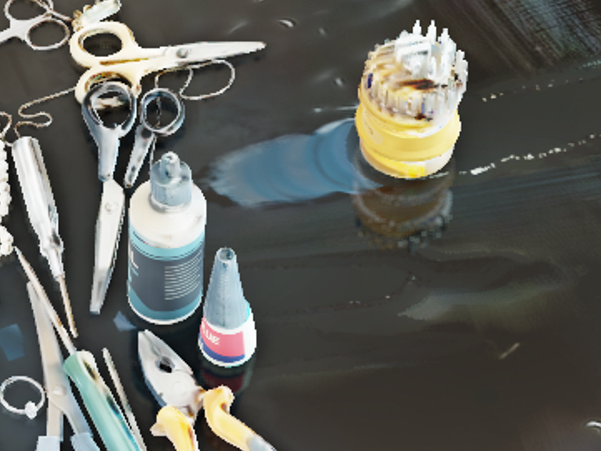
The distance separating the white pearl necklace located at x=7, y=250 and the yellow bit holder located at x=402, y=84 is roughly 0.23 metres.
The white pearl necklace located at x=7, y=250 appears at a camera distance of 1.74 metres.
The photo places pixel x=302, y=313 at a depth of 1.73 metres.
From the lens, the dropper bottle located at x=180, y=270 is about 1.68 metres away.
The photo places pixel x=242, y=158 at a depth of 1.79 metres.
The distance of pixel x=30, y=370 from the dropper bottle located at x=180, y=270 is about 0.10 metres.
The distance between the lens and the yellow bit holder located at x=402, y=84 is 1.73 metres.
